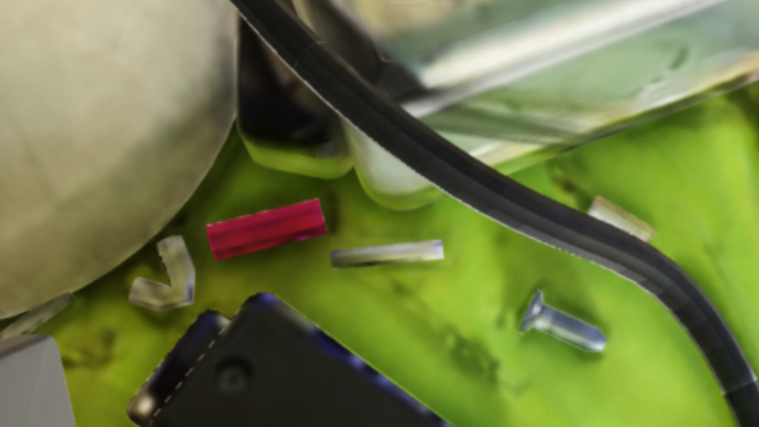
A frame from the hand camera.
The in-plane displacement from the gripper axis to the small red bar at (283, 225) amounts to 4.9 centimeters left and 3.7 centimeters down.
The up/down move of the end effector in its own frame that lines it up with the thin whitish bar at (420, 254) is 4.4 centimeters down.
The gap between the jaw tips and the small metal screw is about 11.8 centimeters.
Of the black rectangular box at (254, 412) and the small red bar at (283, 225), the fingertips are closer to the black rectangular box.
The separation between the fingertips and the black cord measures 9.6 centimeters.
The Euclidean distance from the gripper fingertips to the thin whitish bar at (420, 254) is 12.5 centimeters.
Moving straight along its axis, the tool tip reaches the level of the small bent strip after 11.1 centimeters.
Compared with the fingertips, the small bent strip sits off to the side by 6.8 centimeters left.
